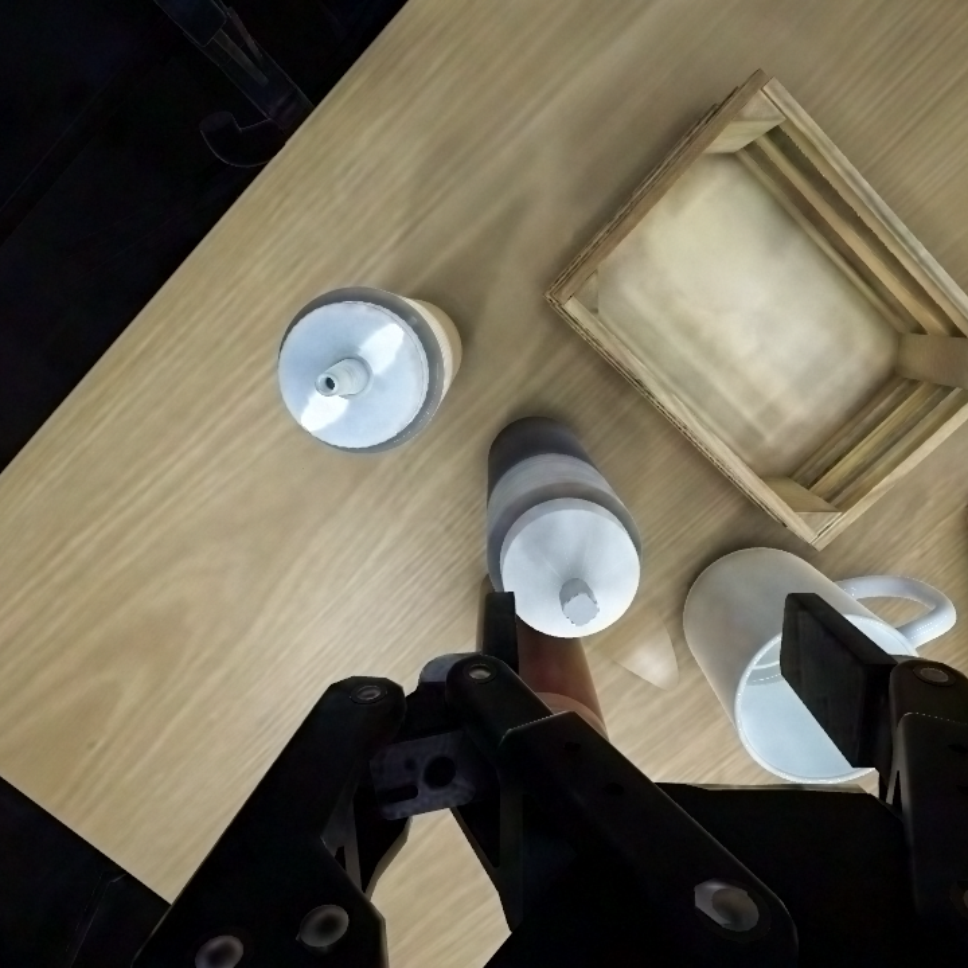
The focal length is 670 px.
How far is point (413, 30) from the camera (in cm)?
29.5
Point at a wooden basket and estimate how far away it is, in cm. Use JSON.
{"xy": [830, 313], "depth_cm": 31.9}
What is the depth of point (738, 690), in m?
0.272
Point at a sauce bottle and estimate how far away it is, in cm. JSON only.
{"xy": [530, 476], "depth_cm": 21.8}
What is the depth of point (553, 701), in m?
0.221
